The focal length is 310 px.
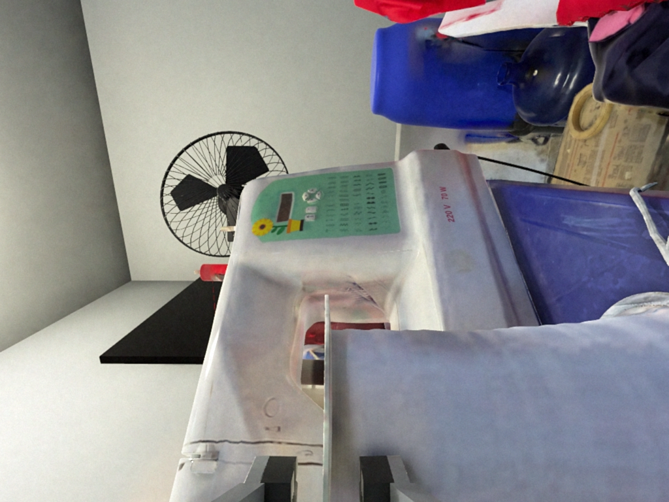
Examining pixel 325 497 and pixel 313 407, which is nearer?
pixel 325 497

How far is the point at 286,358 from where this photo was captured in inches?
12.19

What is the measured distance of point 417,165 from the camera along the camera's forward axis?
36.4cm

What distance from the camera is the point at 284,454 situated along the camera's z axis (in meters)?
0.245

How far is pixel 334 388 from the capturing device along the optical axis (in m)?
0.126

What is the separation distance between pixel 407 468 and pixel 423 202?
261 millimetres

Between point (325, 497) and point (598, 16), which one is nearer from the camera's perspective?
point (325, 497)

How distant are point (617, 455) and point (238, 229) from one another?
0.361 meters

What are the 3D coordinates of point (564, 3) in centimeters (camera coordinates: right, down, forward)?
(36.5, -39.2, 49.4)

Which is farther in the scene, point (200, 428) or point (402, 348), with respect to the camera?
point (200, 428)

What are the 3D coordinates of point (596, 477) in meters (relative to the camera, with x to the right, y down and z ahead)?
(0.094, 0.082, 0.112)

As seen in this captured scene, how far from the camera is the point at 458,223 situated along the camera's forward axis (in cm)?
31.0

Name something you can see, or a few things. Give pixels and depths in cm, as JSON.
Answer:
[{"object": "pink fabric scrap", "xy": [625, 18], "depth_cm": 43.2}, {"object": "beige tape roll", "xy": [573, 121], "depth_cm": 69.1}]

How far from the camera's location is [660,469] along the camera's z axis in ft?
0.363

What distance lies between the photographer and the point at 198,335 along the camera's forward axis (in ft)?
5.150

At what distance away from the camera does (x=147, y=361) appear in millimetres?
1403

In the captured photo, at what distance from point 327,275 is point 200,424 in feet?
0.579

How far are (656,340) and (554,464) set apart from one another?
75mm
